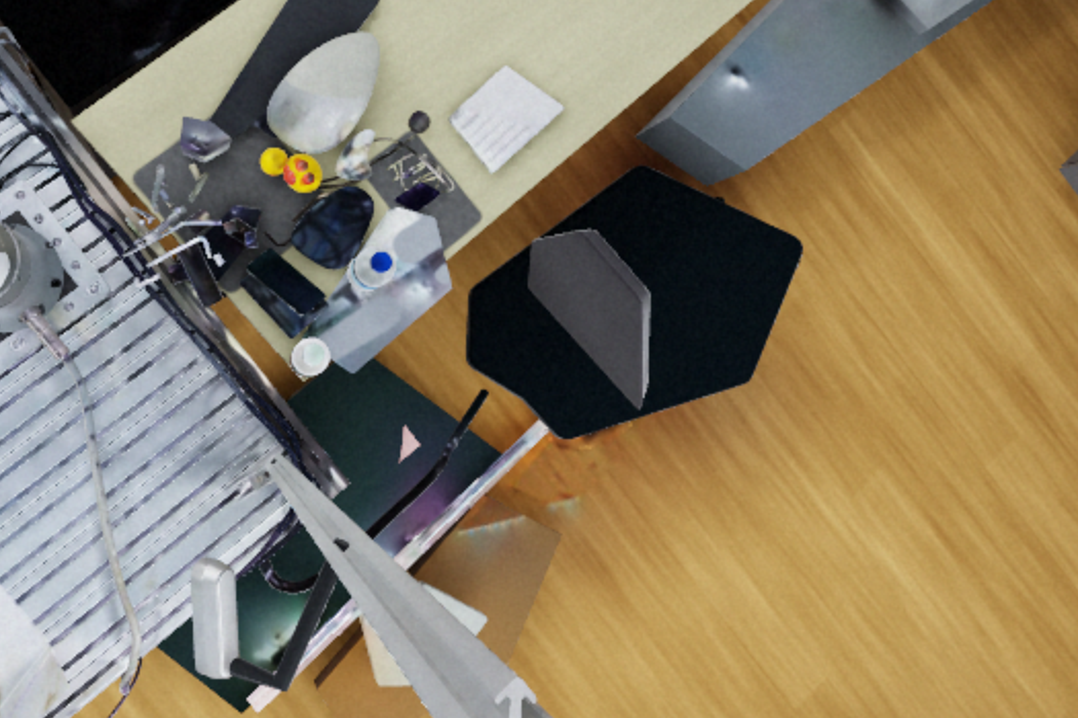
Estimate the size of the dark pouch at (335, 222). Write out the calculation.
True span ≈ 14.4 cm
Edge pixels: (311, 260), (359, 188)
Apparent span = √((359 - 311)² + (260 - 188)²) = 87 px
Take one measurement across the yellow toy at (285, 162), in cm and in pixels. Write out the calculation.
True span ≈ 10.3 cm
Edge pixels: (265, 150), (319, 183)
Apparent span = √((319 - 265)² + (183 - 150)²) = 63 px
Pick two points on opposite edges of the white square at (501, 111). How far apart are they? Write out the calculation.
True span ≈ 12.4 cm
Edge pixels: (480, 88), (528, 141)
Apparent span = √((528 - 480)² + (141 - 88)²) = 72 px
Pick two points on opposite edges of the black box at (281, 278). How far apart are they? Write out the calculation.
True span ≈ 11.8 cm
Edge pixels: (256, 257), (314, 305)
Apparent span = √((314 - 256)² + (305 - 257)²) = 75 px
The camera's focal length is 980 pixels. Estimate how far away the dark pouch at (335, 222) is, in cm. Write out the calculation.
Distance = focal length × true span / apparent span = 980 × 14.4 / 87 = 162.2 cm
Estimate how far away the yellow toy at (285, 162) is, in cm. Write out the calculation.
Distance = focal length × true span / apparent span = 980 × 10.3 / 63 = 160.2 cm
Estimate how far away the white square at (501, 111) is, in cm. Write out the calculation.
Distance = focal length × true span / apparent span = 980 × 12.4 / 72 = 168.8 cm
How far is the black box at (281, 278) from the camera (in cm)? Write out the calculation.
Distance = focal length × true span / apparent span = 980 × 11.8 / 75 = 154.2 cm
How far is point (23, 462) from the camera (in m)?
1.47
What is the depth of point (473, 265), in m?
2.42
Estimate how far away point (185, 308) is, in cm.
153.4
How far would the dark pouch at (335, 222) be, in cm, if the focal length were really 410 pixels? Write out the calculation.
Distance = focal length × true span / apparent span = 410 × 14.4 / 87 = 67.9 cm
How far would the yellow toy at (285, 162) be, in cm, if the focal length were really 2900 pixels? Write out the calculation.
Distance = focal length × true span / apparent span = 2900 × 10.3 / 63 = 474.1 cm
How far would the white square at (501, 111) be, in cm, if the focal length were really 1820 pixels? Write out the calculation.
Distance = focal length × true span / apparent span = 1820 × 12.4 / 72 = 313.4 cm
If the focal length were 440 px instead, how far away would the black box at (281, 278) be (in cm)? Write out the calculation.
Distance = focal length × true span / apparent span = 440 × 11.8 / 75 = 69.2 cm
